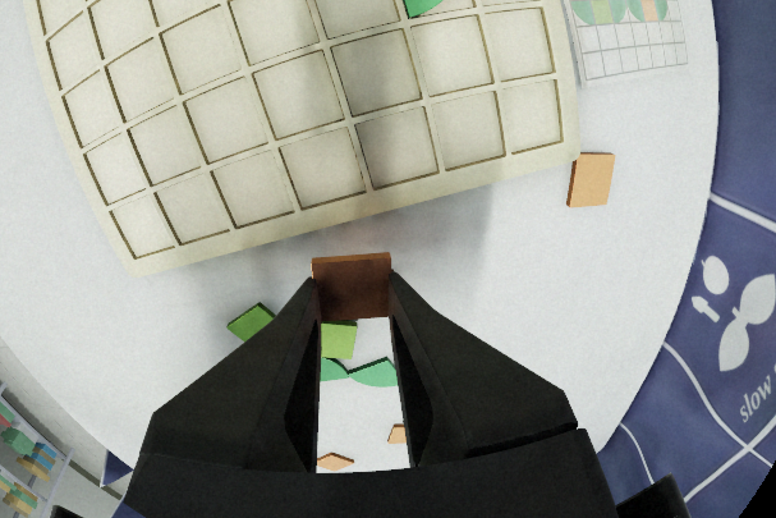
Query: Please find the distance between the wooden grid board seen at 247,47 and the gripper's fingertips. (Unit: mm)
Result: ~94 mm
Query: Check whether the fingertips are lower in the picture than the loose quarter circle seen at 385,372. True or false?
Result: false
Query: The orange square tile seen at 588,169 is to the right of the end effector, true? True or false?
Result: true
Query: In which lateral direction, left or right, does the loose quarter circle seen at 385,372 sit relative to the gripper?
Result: right
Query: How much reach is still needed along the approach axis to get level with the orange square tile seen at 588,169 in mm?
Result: ~33 mm
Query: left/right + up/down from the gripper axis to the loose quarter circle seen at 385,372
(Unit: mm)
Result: 21 mm right, then 88 mm down
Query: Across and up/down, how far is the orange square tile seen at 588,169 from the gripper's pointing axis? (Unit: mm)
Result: 111 mm right, then 34 mm up
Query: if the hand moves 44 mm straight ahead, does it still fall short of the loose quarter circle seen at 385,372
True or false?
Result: false
